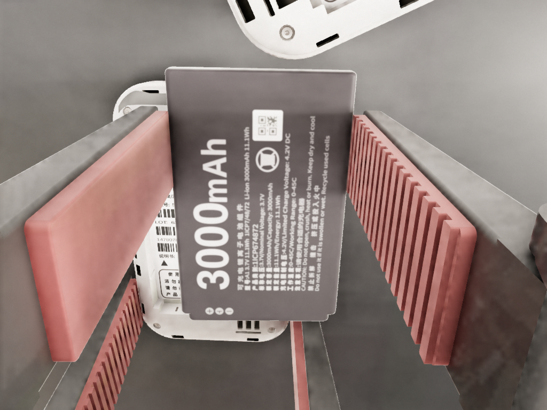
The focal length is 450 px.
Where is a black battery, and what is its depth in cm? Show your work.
Position in the image: (237, 244)
Edge pixels: (173, 193), (346, 195)
Size in pixels = √((346 - 173)² + (195 - 193)²) = 173 px
Actual size ≈ 4.8 cm
Distance = focal length × actual size / size in pixels = 450 × 4.8 / 173 = 12.5 cm
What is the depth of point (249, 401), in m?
0.228
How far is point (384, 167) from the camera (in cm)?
8.6
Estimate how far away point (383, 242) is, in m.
0.085
